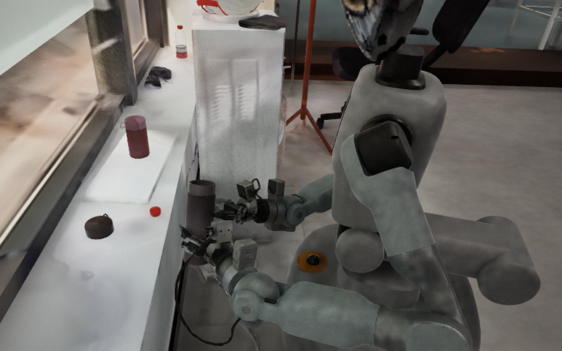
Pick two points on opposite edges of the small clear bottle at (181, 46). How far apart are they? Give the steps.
Real span ≈ 20.1 cm
Edges: (180, 24), (182, 61)
Span in pixels = sqrt((182 - 180)^2 + (61 - 24)^2) = 37 px
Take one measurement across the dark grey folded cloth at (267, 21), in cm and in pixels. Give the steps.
Real span ≈ 14.5 cm
Edges: (240, 20), (287, 23)
Span in pixels = sqrt((287 - 240)^2 + (23 - 20)^2) = 47 px
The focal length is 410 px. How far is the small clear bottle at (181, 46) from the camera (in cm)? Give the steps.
Depth = focal length * real span / span in pixels = 410 * 20.1 / 37 = 222.7 cm
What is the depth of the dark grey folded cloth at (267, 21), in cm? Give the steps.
Depth = focal length * real span / span in pixels = 410 * 14.5 / 47 = 126.5 cm
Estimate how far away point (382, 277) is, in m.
1.099
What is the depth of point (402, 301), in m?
1.086
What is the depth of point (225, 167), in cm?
146.0
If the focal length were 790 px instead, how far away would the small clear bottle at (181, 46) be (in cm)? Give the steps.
Depth = focal length * real span / span in pixels = 790 * 20.1 / 37 = 429.2 cm
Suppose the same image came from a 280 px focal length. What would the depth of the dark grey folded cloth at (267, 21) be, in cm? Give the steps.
Depth = focal length * real span / span in pixels = 280 * 14.5 / 47 = 86.4 cm
